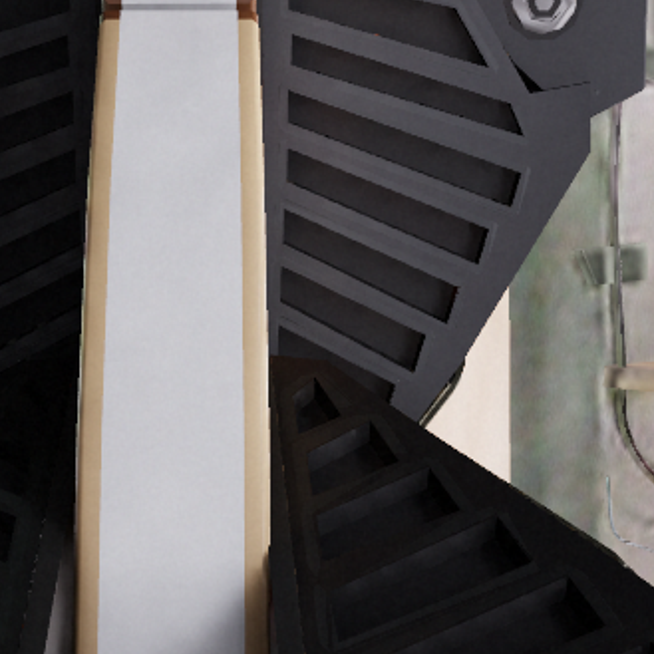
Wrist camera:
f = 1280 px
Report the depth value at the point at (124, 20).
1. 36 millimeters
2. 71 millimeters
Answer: 2
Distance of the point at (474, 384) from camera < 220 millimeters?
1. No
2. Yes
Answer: 1
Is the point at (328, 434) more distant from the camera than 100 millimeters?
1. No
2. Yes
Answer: 1
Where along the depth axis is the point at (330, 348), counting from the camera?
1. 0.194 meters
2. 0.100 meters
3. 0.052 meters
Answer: 2
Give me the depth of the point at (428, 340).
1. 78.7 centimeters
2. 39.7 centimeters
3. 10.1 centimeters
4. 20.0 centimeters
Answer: 3
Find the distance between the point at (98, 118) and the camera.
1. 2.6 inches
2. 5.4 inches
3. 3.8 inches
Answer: 1
